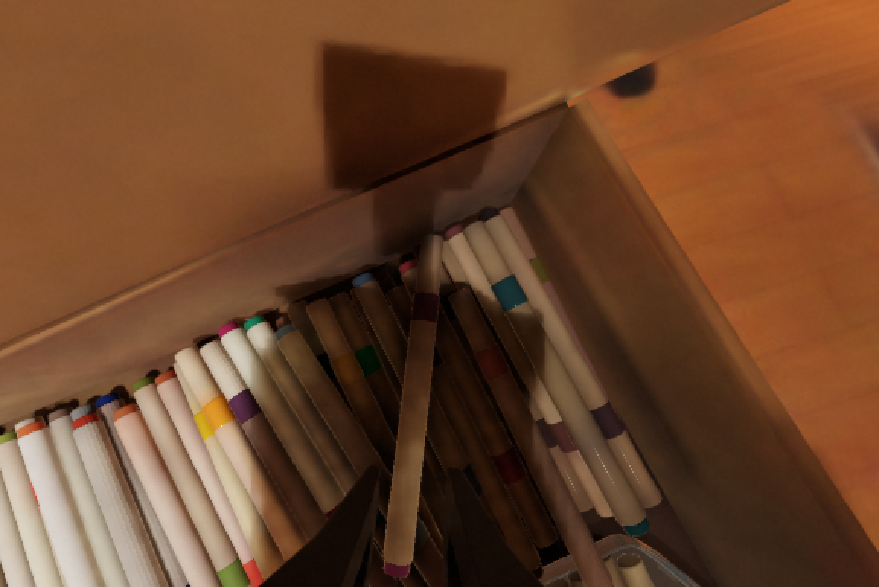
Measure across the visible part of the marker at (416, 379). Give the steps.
Actual size ≈ 12.6 cm
Endpoints: (396, 577), (431, 233)
Size in the image = sqrt((431 - 396)^2 + (577 - 233)^2) = 346 px
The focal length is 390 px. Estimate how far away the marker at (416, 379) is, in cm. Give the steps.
Depth = focal length * actual size / size in the image = 390 * 12.6 / 346 = 14.2 cm
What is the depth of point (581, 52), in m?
0.10
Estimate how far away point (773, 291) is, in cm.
64.1
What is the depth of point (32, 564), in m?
0.16
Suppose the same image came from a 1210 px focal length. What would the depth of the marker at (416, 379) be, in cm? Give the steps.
Depth = focal length * actual size / size in the image = 1210 * 12.6 / 346 = 44.1 cm
